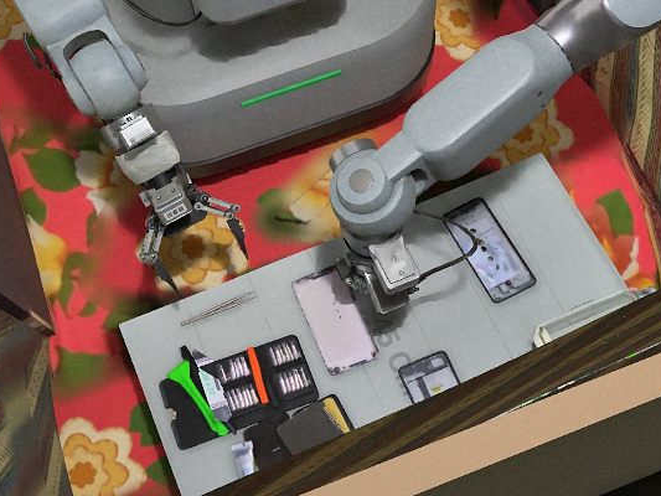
* **front-most of the flat pry blade @ (217,398), the spot at pixel (65,332):** The flat pry blade @ (217,398).
* **distance from camera to the black phone back cover @ (261,437):** 3.9 feet.
* **depth reading for the pink phone back cover @ (340,351):** 4.0 feet.
* **the silver glue tube @ (242,468) camera distance:** 3.8 feet.
* **foreground pick, the spot at pixel (639,201) vs the spot at pixel (186,216):** The spot at pixel (186,216).
* **distance from the flat pry blade @ (217,398) to the black phone back cover @ (261,437):** 0.3 feet.
* **point-to-point distance the black screwdriver bit case @ (290,387)–the pink phone back cover @ (340,351):** 0.3 feet.
